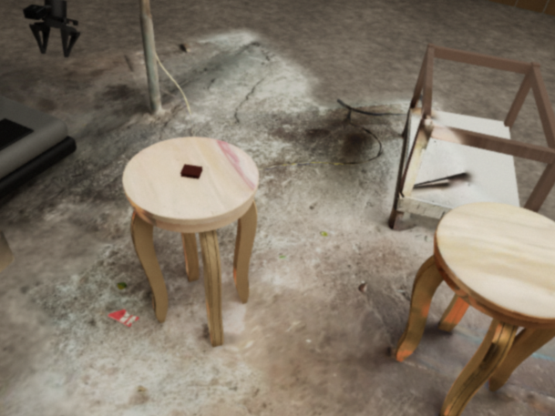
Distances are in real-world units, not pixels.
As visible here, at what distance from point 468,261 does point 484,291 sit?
0.264 ft

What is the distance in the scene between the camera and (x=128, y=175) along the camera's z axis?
1.120m

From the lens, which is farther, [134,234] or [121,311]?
[121,311]

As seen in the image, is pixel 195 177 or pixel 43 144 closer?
pixel 195 177

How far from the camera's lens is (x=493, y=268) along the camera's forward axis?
1.018 m

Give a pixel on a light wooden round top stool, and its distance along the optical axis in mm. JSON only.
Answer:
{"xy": [228, 182], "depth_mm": 1128}

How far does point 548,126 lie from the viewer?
1609 mm

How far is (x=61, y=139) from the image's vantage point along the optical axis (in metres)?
1.870

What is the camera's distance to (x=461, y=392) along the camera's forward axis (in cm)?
114.9

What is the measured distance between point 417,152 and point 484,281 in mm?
684

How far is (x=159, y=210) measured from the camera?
103.6 centimetres

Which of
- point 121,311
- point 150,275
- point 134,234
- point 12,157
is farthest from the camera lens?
point 12,157

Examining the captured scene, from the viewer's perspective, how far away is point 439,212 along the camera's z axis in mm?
1688

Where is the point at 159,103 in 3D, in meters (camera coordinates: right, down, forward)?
(-0.545, -0.479, 2.235)

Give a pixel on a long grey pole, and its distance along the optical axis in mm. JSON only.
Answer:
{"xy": [150, 74], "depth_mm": 2140}

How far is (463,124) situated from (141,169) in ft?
4.859

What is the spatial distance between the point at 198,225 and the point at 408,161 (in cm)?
86.0

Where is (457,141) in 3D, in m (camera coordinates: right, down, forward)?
(0.555, -0.204, 1.531)

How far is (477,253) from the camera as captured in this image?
104.7cm
